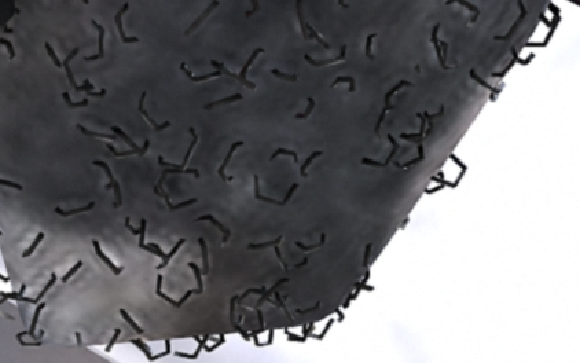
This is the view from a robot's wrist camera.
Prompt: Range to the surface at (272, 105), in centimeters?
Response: 15.7 centimeters

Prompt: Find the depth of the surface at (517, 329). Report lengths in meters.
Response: 0.297 meters

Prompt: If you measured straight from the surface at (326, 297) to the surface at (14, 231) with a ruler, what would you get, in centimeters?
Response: 4.7 centimeters

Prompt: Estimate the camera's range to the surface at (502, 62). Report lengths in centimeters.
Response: 16.8 centimeters

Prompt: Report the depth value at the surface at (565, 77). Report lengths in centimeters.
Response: 33.7 centimeters

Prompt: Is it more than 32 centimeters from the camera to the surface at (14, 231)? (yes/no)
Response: no

